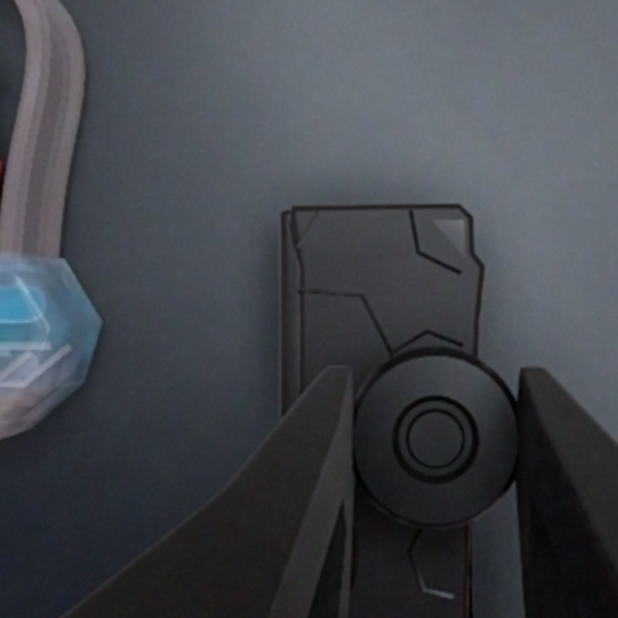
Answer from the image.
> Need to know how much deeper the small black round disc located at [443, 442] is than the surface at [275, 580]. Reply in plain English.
Approximately 46 mm.
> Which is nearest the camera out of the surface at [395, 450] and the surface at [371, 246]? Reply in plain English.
The surface at [395, 450] is the nearer one.
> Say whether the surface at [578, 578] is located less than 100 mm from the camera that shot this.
yes
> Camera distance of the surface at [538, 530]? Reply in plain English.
Around 101 mm.
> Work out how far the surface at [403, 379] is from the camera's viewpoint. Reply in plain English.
Around 112 mm.
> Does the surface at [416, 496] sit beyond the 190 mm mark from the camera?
no
